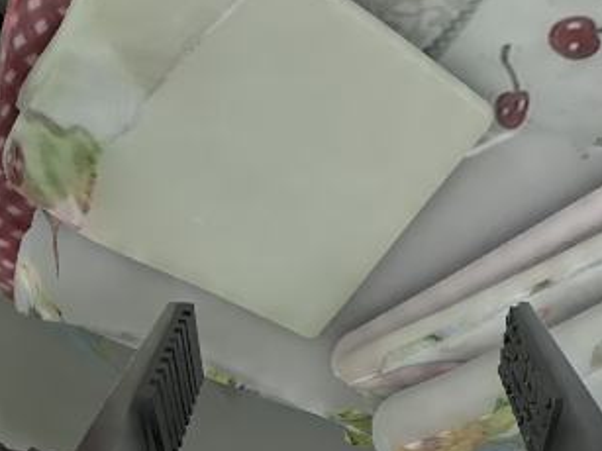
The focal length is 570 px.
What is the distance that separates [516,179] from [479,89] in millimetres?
45

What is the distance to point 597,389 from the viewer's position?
7.97 inches

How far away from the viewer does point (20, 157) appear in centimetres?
20.6

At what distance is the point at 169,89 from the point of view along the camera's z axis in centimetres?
19.3

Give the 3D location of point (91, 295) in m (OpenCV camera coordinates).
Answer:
(-0.103, 0.035, 0.269)

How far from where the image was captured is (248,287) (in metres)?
0.245

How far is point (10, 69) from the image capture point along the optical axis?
19.4 centimetres

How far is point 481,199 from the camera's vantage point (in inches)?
9.24

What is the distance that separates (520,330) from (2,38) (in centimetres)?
19.9

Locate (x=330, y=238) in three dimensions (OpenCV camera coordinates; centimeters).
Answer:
(1.2, 0.5, 22.9)

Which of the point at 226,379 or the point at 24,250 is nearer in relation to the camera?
the point at 24,250

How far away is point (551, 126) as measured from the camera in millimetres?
214

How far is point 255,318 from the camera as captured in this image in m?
0.275

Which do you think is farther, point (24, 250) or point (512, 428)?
point (24, 250)

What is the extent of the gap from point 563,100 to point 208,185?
0.144 m

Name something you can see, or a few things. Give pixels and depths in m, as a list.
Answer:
- folded cream towel [177,73]: 0.190 m

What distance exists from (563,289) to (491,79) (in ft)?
0.285

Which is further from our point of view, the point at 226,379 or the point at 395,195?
the point at 226,379
